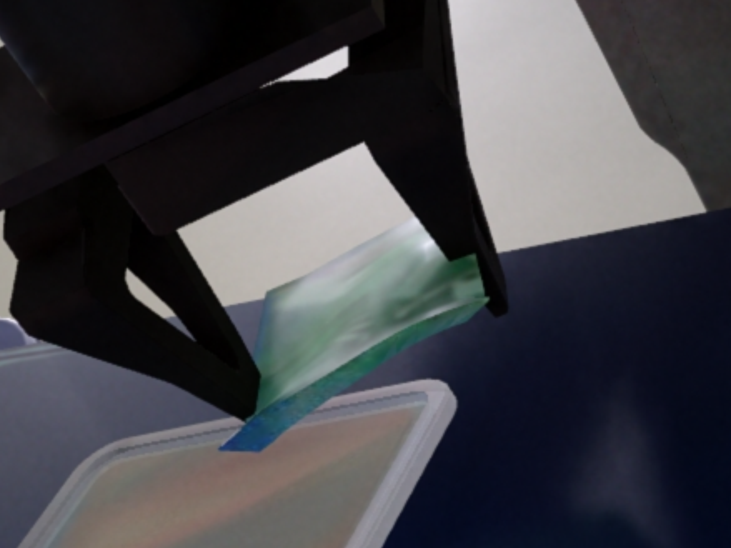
* **line length the spot at pixel (x=325, y=144) to the spot at pixel (x=663, y=244) (inches):** 6.7
* **the spot at pixel (x=325, y=144) depth estimate (inches):** 17.7
* **closest to lens, the spot at pixel (x=675, y=222) or the spot at pixel (x=62, y=362):** spot at pixel (x=675, y=222)
* **real distance the spot at pixel (x=62, y=362) to the spot at pixel (x=675, y=222) (inches):** 9.3
* **range to the spot at pixel (x=105, y=150) (inches):** 17.6
* **the spot at pixel (x=510, y=497) range from camera (inches):** 20.6
